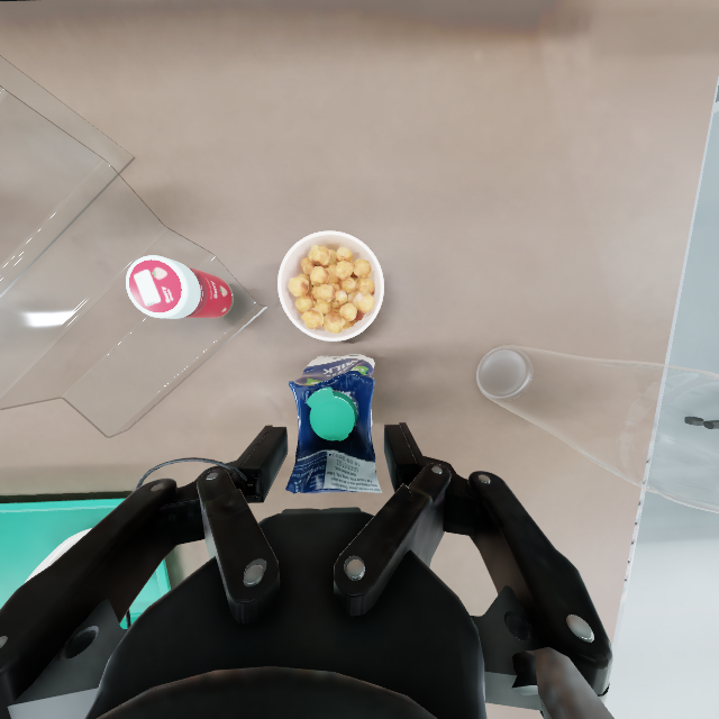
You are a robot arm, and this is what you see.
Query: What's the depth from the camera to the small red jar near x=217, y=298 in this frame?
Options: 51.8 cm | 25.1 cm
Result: 25.1 cm
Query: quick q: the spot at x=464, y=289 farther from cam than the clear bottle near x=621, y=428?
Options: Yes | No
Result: Yes
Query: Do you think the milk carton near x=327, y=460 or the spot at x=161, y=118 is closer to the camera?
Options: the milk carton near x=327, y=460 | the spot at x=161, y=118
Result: the milk carton near x=327, y=460
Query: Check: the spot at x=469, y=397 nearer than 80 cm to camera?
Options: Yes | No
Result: Yes
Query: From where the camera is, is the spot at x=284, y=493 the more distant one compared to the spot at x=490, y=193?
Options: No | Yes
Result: Yes
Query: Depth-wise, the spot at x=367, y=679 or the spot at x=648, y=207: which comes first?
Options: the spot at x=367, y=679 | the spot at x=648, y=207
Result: the spot at x=367, y=679
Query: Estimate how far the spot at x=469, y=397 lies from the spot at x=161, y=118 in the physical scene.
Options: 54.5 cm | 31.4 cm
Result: 54.5 cm
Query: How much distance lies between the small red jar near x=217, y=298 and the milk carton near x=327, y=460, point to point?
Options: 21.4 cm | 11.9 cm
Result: 21.4 cm
